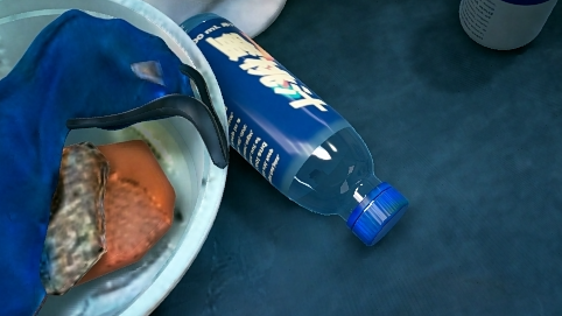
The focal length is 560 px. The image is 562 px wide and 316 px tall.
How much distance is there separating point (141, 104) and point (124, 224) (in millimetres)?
87

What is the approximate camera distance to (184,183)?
16.57 inches

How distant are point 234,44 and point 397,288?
0.202m

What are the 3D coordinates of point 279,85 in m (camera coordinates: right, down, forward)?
(-0.001, -0.048, 0.373)

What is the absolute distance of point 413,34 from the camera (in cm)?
45.5

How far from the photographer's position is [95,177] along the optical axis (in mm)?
378

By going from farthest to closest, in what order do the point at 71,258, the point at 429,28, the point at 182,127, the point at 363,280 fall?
1. the point at 429,28
2. the point at 182,127
3. the point at 363,280
4. the point at 71,258

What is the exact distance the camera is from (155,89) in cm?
34.3

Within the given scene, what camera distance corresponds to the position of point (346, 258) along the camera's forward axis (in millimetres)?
390

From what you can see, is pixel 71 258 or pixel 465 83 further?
pixel 465 83

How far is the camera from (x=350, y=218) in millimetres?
356

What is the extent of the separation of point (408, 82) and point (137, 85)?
209mm

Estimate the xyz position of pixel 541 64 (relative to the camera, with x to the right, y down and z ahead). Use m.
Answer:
(0.203, -0.073, 0.433)

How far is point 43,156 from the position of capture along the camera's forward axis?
1.223ft

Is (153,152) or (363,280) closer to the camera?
(363,280)

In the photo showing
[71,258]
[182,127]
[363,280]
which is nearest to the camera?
[71,258]

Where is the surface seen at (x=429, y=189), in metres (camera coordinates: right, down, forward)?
(0.108, 0.023, 0.403)

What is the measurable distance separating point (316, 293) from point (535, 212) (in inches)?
6.48

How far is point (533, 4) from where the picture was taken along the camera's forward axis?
0.379 meters

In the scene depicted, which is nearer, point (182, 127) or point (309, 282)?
point (309, 282)

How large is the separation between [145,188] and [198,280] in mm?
75

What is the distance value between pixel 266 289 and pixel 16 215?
6.62 inches

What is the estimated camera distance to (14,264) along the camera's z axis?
346 mm
